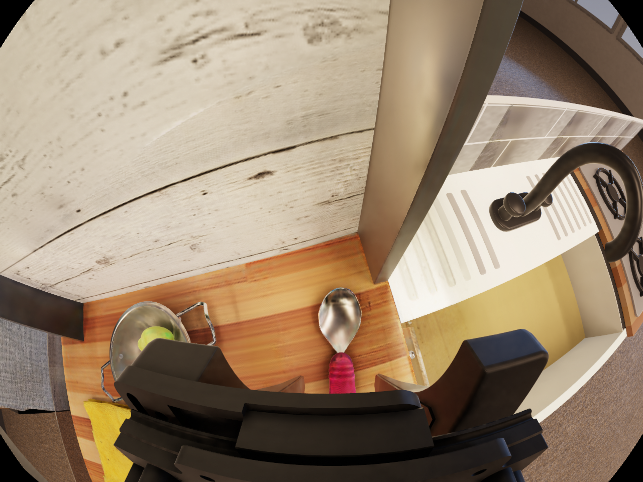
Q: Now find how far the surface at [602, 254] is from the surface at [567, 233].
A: 100mm
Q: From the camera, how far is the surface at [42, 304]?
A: 143mm
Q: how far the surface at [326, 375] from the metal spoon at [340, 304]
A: 56mm
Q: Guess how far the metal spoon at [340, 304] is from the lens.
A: 191mm
